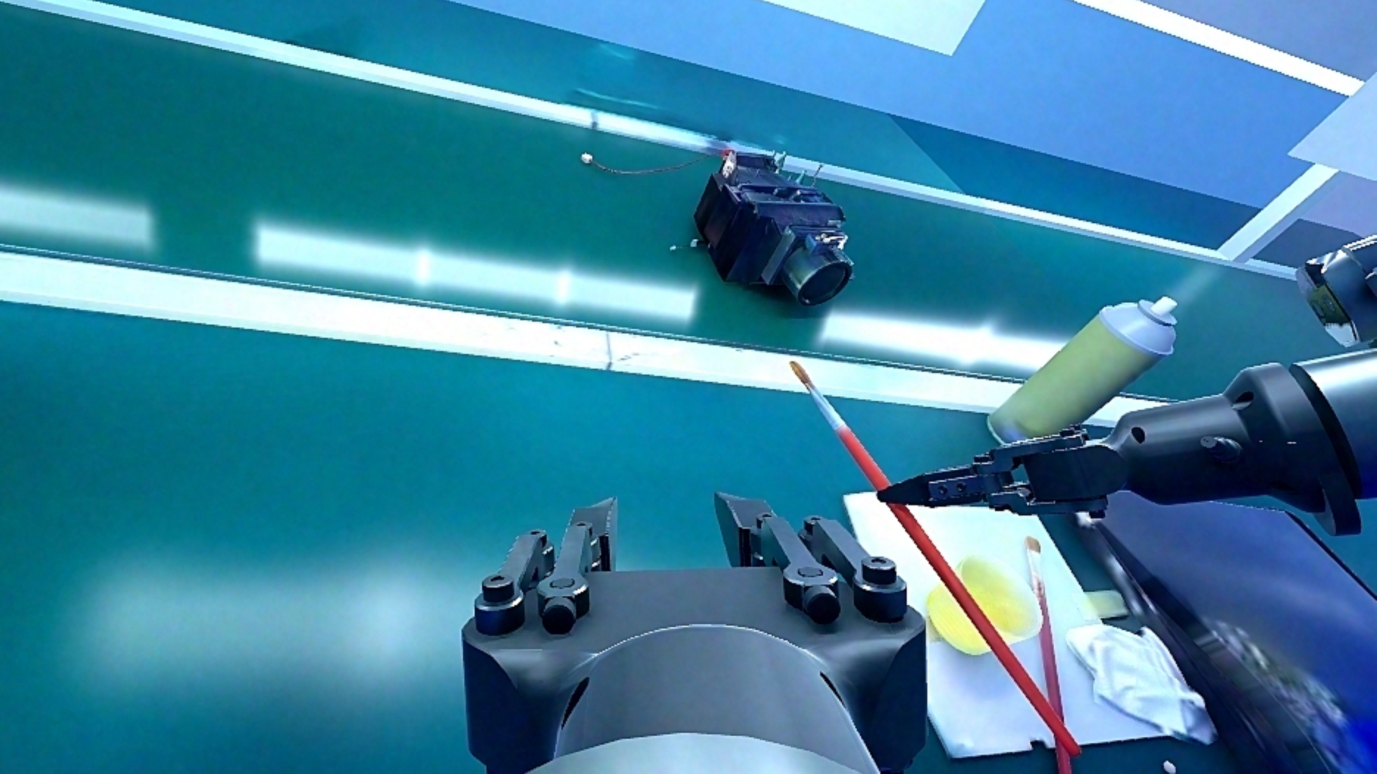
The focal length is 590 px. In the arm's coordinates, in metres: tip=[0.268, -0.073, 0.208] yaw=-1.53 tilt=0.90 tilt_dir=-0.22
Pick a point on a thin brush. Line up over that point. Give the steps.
Thin brush: at (1048, 670)
Going straight down, the gripper lands at: (569, 668)
Offset right in the picture ≈ 0.360 m
Offset up in the picture ≈ 0.019 m
Picture right, in the arm's axes = (cos(yaw), sin(yaw)) = (cos(-1.53), sin(-1.53)) = (0.041, -0.999)
Picture up, in the arm's axes = (-sin(yaw), cos(yaw)) = (0.999, 0.041)
Move = offset right × picture right + offset up × picture up = 0.360 × (0.041, -0.999) + 0.019 × (0.999, 0.041) = (0.034, -0.359) m
New position = tip + move = (0.268, -0.073) + (0.034, -0.359) = (0.302, -0.432) m
Distance to move = √(0.034² + (-0.359)²) = 0.361 m
Lined up already (within 0.02 m)? 0.361 ≥ 0.02, so no
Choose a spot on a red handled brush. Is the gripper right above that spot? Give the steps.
Red handled brush: at (1052, 723)
Going straight down, the gripper lands at: (569, 668)
Offset right in the picture ≈ 0.253 m
Offset up in the picture ≈ -0.039 m
Picture right, in the arm's axes = (cos(yaw), sin(yaw)) = (cos(-1.53), sin(-1.53)) = (0.041, -0.999)
Picture up, in the arm's axes = (-sin(yaw), cos(yaw)) = (0.999, 0.041)
Move = offset right × picture right + offset up × picture up = 0.253 × (0.041, -0.999) + (-0.039) × (0.999, 0.041) = (-0.029, -0.254) m
New position = tip + move = (0.268, -0.073) + (-0.029, -0.254) = (0.239, -0.327) m
Distance to move = √((-0.029)² + (-0.254)²) = 0.256 m
Lined up (within 0.02 m)? 0.256 ≥ 0.02, so no
